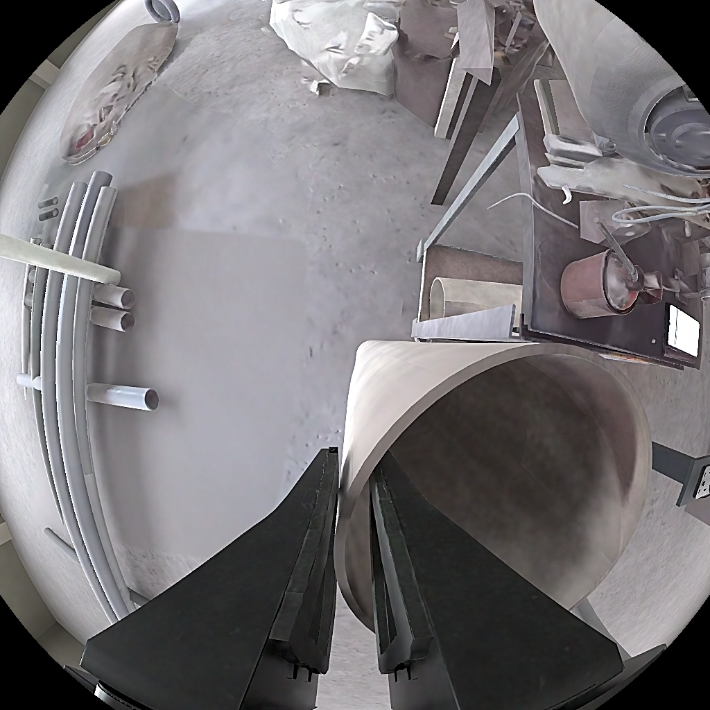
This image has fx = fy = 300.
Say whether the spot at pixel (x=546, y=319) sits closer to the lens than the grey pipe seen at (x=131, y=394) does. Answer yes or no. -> Yes.
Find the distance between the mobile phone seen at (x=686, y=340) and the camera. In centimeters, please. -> Estimated at 29.3 cm.
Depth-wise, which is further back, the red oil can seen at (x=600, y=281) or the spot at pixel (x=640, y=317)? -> The spot at pixel (x=640, y=317), it's more distant.
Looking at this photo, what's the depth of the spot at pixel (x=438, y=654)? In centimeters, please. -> Somewhere near 1.9 cm.
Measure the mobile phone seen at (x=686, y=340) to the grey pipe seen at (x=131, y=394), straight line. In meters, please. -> ~1.999 m
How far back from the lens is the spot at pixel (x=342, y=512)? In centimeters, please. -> It's 6.1 cm away.
